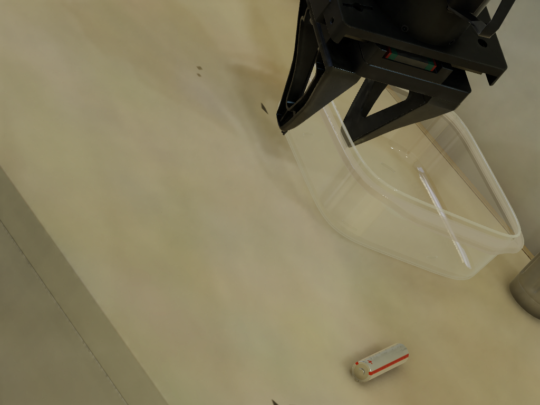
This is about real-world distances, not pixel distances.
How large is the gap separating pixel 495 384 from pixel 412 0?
21.0 cm

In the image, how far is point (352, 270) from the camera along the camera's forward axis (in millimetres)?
985

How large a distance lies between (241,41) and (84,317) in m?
0.340

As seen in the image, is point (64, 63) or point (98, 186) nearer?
point (98, 186)

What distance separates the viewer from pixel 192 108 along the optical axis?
101.3cm

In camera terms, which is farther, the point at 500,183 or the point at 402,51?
the point at 500,183

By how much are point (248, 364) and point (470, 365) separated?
17.8cm

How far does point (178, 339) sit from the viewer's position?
832 millimetres

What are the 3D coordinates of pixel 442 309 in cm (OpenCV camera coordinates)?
(9.2, 5.8, 101.6)

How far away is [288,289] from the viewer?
92.8 centimetres

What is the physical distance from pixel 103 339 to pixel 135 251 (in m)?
0.066

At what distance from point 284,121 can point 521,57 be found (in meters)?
0.212

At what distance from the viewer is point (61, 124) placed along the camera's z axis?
912mm

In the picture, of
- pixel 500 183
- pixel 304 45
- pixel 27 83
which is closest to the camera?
pixel 27 83

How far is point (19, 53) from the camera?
3.082 ft

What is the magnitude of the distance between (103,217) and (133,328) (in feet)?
0.244

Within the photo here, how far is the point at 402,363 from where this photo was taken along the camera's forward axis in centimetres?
94.3

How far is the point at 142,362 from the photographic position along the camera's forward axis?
31.53 inches

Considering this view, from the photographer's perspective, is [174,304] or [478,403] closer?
[174,304]

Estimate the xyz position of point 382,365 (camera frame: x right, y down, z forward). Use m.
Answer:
(0.054, 0.078, 0.907)

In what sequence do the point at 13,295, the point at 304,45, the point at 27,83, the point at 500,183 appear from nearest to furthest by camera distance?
the point at 13,295 < the point at 27,83 < the point at 304,45 < the point at 500,183

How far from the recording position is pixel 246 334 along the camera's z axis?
34.28 inches

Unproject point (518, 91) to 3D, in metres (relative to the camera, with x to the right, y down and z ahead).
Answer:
(0.151, -0.068, 1.154)
